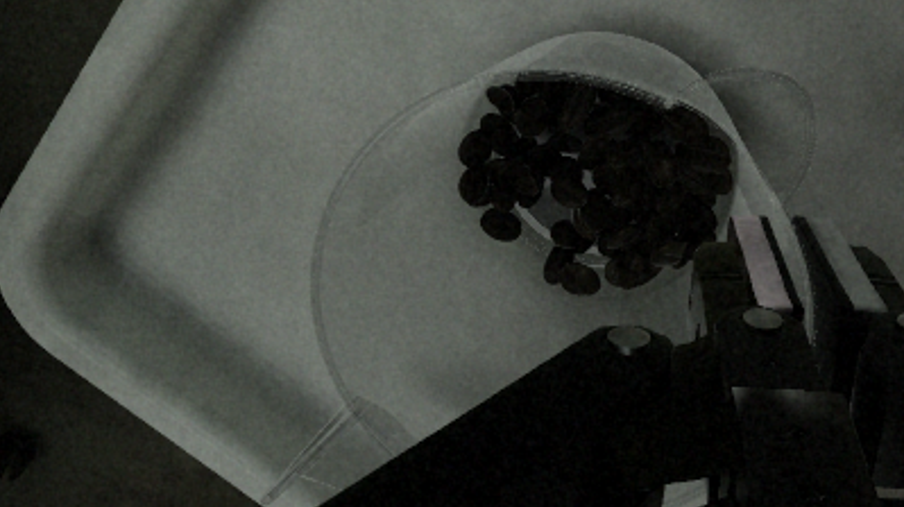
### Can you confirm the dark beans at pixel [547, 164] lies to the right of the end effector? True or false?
False

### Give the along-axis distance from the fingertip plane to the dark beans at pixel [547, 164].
Moving straight along its axis, the tool tip reaches the level of the dark beans at pixel [547, 164] after 5.6cm.

